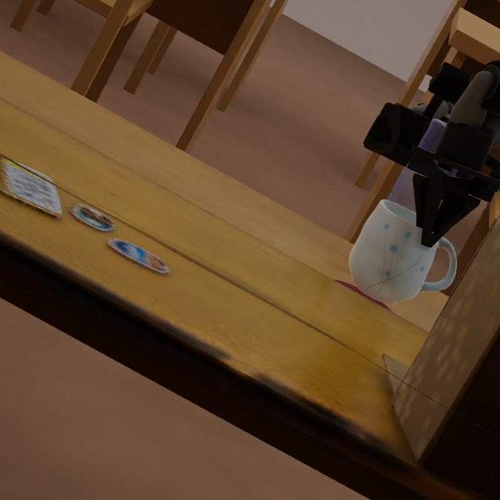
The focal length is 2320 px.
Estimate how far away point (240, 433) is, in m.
4.53
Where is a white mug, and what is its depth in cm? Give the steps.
Location: (380, 259)
Edge pixels: (357, 237), (450, 283)
Span in the image = √((450 − 357)² + (283 − 237)²) = 104 px
Physical span ≈ 12.5 cm
Distance = focal length × physical span ÷ span in the image = 2320 × 12.5 ÷ 104 = 278.8 cm
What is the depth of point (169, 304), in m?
2.15
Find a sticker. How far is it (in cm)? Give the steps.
Location: (94, 216)
Edge pixels: (69, 206), (113, 228)
Span in the image = √((113 − 69)² + (228 − 206)²) = 49 px
Physical span ≈ 4.8 cm
Distance = focal length × physical span ÷ span in the image = 2320 × 4.8 ÷ 49 = 227.3 cm
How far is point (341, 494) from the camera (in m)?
4.50
